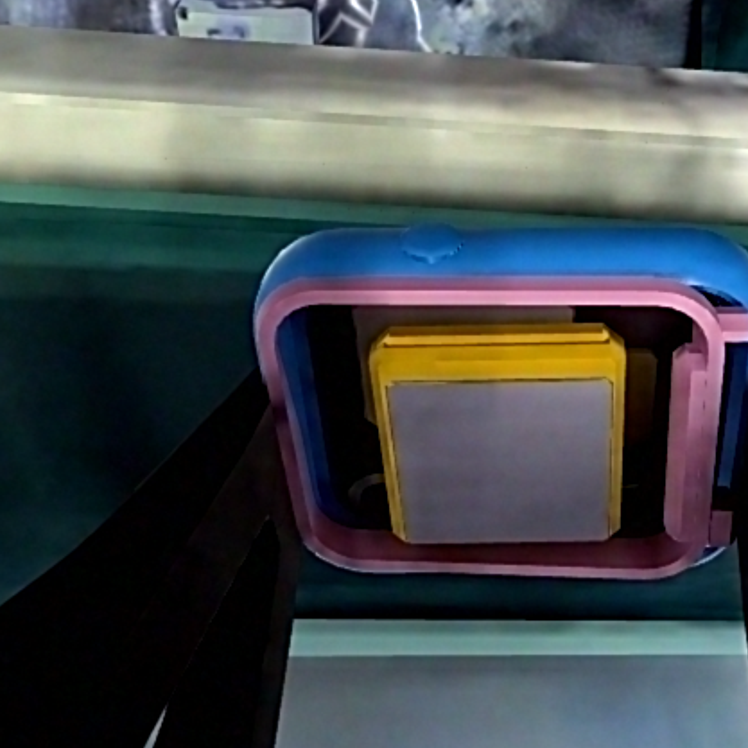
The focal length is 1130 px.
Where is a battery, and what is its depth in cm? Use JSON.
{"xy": [524, 426], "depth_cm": 10.3}
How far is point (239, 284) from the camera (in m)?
0.158
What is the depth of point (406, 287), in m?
0.094
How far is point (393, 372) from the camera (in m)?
0.099
